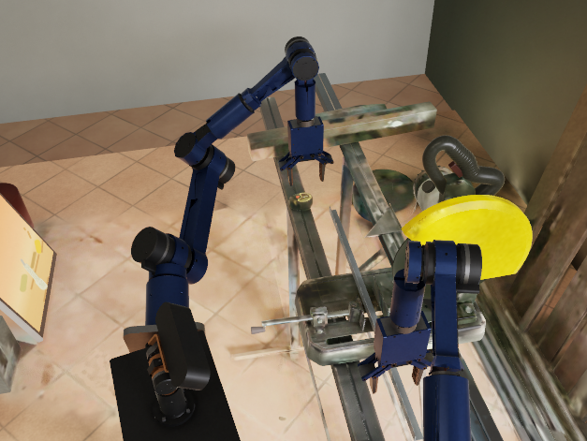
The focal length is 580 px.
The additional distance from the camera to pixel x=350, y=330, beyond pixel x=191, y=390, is 0.40 meters.
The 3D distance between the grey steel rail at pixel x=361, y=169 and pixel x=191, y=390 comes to 1.17 meters.
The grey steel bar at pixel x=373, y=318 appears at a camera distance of 1.45 meters.
